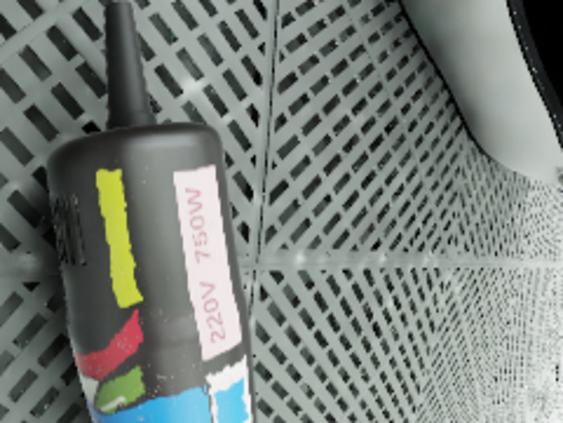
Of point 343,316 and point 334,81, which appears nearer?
point 334,81

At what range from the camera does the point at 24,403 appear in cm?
13.9

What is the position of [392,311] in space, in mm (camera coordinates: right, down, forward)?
(80, 67, 291)

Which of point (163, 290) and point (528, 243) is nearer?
point (163, 290)

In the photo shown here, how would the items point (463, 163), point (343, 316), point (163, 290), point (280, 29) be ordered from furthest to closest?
point (463, 163) > point (343, 316) > point (280, 29) > point (163, 290)

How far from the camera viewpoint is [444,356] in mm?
360

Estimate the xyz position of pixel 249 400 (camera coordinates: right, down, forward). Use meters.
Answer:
(-0.010, 0.064, 0.135)

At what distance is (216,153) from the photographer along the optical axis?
12.6cm

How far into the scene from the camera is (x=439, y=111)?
318 millimetres

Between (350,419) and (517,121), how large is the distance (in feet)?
0.777

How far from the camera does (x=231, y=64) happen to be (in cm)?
19.2

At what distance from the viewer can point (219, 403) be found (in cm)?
12.2

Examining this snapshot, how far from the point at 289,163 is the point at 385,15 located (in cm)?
13.2

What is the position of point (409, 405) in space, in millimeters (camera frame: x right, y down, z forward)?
(116, 160, 335)

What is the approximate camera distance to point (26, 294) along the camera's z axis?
14.0cm

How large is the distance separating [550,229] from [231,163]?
54.0 centimetres

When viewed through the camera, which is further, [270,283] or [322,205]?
[322,205]

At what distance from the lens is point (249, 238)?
20.6 centimetres

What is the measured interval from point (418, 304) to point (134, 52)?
269mm

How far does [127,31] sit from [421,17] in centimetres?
19.4

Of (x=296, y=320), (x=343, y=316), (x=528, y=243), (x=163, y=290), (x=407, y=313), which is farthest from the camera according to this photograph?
(x=528, y=243)

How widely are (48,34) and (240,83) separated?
88 mm

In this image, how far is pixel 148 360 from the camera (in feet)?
0.359
